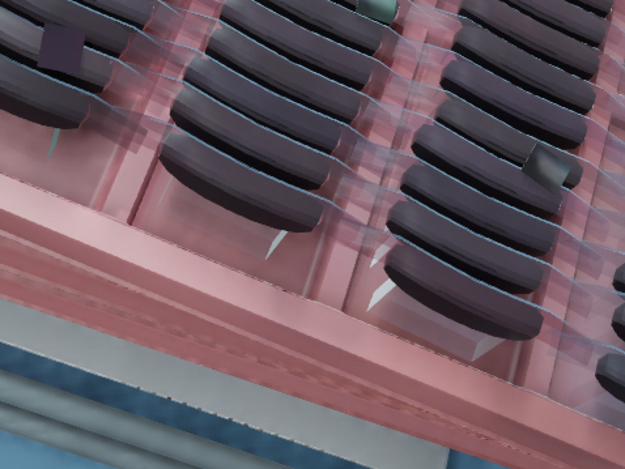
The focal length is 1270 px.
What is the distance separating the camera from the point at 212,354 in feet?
2.534

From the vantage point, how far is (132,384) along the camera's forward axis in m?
1.100

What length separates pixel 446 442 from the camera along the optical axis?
2.663 ft

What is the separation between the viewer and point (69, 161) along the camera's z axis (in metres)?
0.656

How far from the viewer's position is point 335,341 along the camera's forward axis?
641 mm

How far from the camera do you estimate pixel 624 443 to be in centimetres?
66.8

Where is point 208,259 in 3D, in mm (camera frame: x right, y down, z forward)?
(-52, 12, 637)

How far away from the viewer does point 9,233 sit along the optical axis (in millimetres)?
632

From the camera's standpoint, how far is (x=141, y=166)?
656 mm

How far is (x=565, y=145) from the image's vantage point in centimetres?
68.9
